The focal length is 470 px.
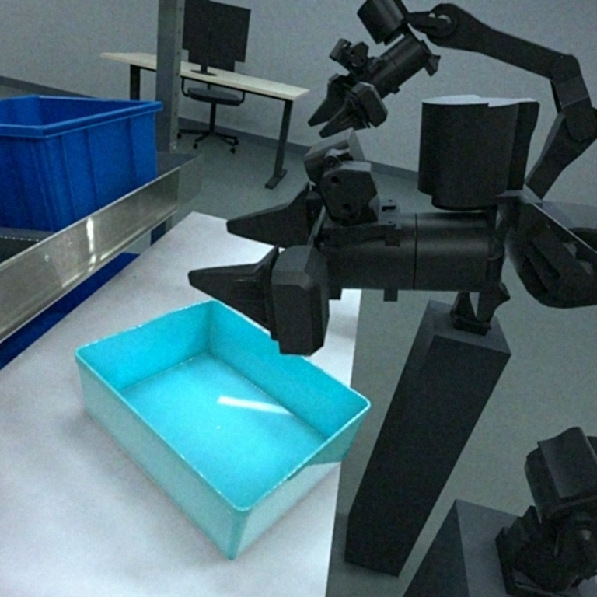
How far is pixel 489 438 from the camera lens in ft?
5.55

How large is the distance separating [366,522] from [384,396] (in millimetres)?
723

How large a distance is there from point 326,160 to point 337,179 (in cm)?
2.1

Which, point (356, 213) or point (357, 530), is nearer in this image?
point (356, 213)

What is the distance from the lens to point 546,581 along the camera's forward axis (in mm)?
438

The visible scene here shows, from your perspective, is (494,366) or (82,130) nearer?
(82,130)

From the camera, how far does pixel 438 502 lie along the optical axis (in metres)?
1.41

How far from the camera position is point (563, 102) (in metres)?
0.68

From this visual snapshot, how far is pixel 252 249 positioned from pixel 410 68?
22.12 inches

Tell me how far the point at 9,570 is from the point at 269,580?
0.800 feet

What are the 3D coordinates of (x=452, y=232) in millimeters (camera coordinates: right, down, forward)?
(102, -44, 310)

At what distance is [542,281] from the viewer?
0.31 m

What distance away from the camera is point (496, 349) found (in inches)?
33.09

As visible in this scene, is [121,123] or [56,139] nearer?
[56,139]

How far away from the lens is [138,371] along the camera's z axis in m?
0.67

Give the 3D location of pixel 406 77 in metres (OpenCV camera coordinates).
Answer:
(0.171, -0.352, 0.744)

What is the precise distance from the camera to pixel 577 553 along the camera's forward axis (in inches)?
15.43
